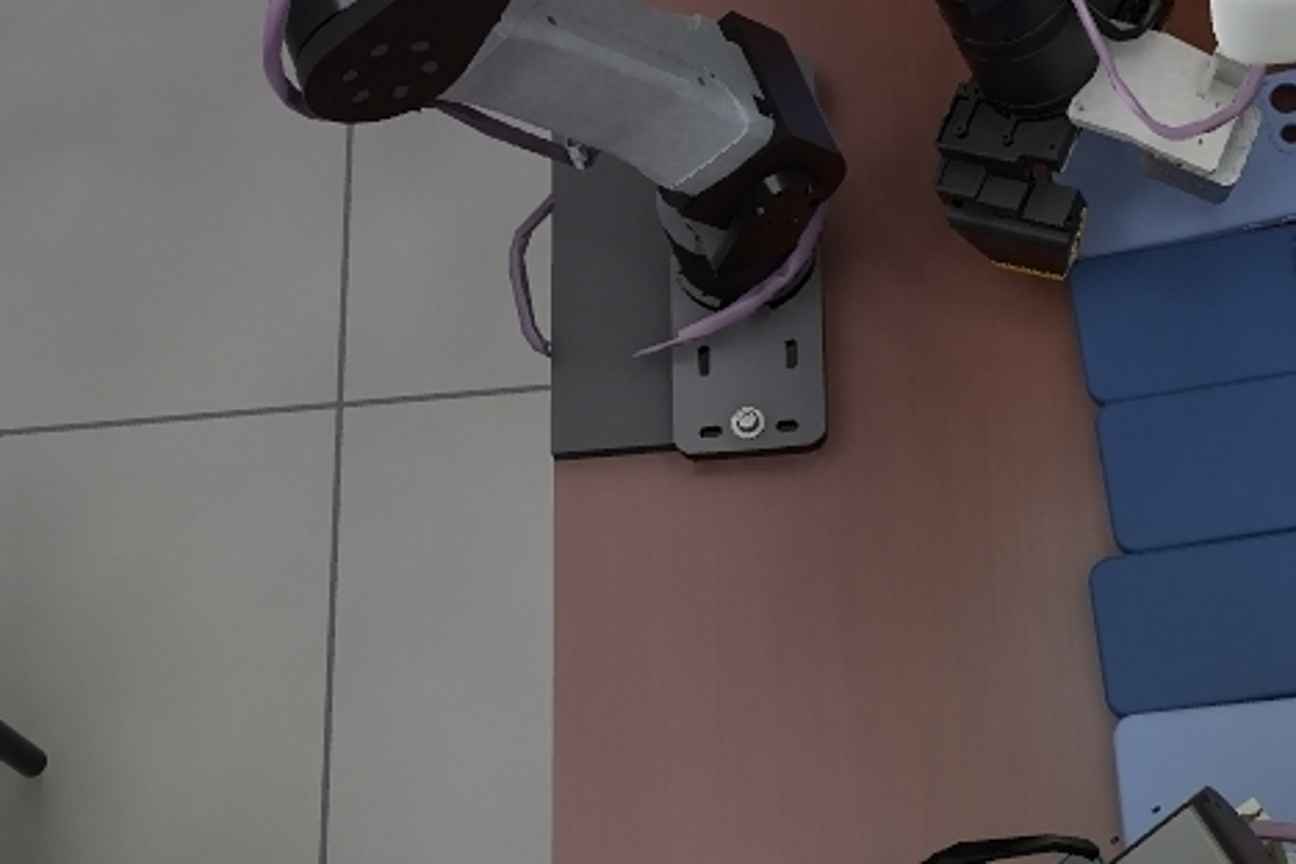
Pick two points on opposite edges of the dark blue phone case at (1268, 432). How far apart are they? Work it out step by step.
Physical span ~ 7.3 cm
Edges: (1260, 376), (1284, 531)
Span in pixels = sqrt((1284 - 1260)**2 + (531 - 376)**2) = 157 px
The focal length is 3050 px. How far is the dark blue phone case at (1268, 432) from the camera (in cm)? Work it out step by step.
Depth = focal length * physical span / span in pixels = 3050 * 7.3 / 157 = 141.8 cm
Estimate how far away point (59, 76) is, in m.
2.387
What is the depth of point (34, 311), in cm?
230.1
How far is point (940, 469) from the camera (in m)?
1.376
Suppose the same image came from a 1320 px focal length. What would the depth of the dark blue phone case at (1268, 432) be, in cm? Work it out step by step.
Depth = focal length * physical span / span in pixels = 1320 * 7.3 / 157 = 61.4 cm
